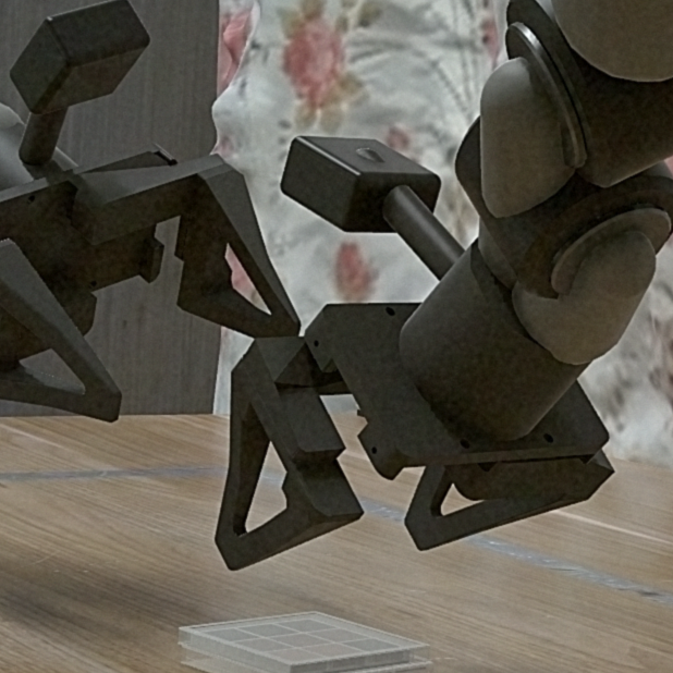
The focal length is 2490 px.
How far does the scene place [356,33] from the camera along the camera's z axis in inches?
67.88

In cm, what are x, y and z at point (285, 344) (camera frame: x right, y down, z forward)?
(-1.7, 0.3, 84.0)

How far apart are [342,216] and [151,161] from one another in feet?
0.598

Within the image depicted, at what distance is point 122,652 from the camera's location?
93.2cm

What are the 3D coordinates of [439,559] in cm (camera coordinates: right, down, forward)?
(4.8, 10.5, 116.7)

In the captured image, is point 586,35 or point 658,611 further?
point 658,611

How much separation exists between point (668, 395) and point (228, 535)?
0.690 metres

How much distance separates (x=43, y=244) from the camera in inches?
40.24

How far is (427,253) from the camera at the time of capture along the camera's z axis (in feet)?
2.821

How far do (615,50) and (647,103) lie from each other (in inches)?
1.45

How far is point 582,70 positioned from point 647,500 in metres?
0.720

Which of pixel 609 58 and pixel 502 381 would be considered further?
pixel 502 381

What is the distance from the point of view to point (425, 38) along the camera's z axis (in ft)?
5.612

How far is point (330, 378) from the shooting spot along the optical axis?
847mm

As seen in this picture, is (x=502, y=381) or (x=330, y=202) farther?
(x=330, y=202)

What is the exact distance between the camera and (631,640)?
1.010 m

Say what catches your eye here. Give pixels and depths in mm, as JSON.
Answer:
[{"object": "eyeshadow palette", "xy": [307, 658], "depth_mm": 886}]

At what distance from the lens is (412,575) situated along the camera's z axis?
112.2cm
